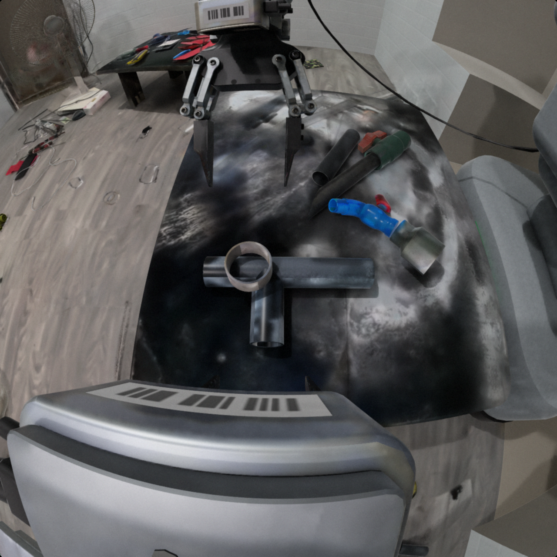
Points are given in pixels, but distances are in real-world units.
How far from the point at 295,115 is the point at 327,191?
139 mm

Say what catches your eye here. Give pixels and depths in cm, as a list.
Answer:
- ring (236, 248): 25.4 cm
- short grey pipe (350, 138): 36.1 cm

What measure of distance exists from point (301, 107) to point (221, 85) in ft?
0.224

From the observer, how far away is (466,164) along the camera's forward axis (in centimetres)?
45.1

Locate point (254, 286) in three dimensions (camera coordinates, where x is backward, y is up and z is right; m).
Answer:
(-0.243, -0.007, -0.021)

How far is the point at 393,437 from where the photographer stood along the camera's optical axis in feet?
0.061

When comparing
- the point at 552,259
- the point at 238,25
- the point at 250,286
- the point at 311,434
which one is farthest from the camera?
the point at 552,259

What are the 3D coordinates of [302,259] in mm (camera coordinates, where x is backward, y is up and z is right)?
(-269, 19, 24)

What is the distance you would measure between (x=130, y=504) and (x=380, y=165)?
0.412 meters

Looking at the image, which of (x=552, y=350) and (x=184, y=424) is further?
(x=552, y=350)

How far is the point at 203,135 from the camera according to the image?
0.648 feet

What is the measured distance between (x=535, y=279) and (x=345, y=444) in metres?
0.495

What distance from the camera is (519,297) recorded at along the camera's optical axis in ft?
0.980

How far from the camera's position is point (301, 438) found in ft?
0.061

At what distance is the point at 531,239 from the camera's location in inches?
12.73

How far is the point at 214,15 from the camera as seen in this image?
104 millimetres

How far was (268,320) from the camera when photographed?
0.242 meters
